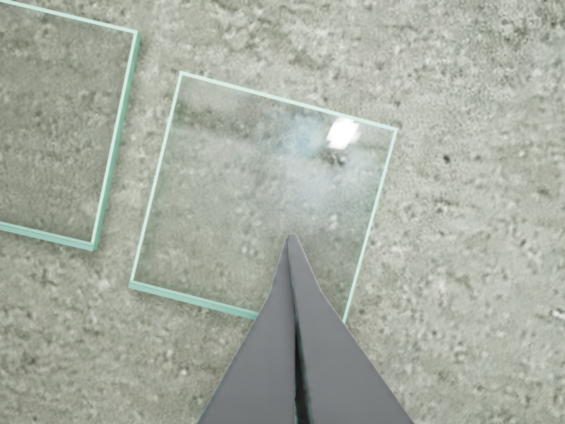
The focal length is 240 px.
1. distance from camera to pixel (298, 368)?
About 81mm.
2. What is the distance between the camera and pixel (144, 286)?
About 109mm.
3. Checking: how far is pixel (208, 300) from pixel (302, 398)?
About 55mm.
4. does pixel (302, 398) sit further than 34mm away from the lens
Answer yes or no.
Yes.
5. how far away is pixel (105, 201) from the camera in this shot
About 109mm.
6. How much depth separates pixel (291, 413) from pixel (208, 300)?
About 67mm.
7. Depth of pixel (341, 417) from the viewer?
About 40mm.
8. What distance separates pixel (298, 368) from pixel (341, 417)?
About 46mm.
